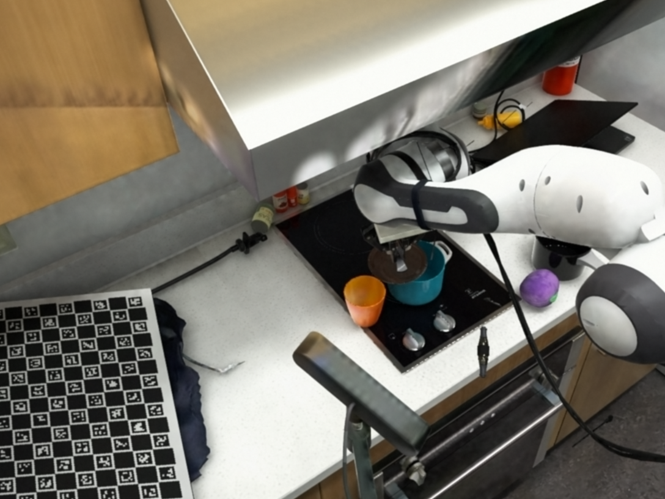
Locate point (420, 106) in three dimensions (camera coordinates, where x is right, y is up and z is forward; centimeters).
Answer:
(10.3, 16.7, 76.6)

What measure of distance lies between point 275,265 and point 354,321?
0.234 m

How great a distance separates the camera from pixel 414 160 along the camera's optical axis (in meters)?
0.932

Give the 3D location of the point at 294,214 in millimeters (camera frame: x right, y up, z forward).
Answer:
(-88, 79, 1522)

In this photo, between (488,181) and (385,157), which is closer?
(488,181)

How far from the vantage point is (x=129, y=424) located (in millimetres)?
1104

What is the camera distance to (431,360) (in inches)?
48.36

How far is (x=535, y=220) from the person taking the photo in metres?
0.757

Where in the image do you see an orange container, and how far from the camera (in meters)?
[371, 288], 1.288 meters

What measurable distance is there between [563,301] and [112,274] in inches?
36.55

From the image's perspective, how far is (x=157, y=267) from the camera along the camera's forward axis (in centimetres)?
143.4

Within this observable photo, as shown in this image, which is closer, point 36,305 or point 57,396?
point 57,396

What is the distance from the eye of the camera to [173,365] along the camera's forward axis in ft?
3.856

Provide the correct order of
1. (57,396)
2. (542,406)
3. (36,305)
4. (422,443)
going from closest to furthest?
(422,443) < (57,396) < (36,305) < (542,406)

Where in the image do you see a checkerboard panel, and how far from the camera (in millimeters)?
(94, 393), 1139 millimeters

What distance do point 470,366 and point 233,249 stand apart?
0.549m

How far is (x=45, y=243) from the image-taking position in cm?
128.5

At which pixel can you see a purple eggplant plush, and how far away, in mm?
[538,292], 1257 mm

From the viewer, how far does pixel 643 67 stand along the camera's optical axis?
1722mm

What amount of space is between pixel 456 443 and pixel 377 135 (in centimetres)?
82.7
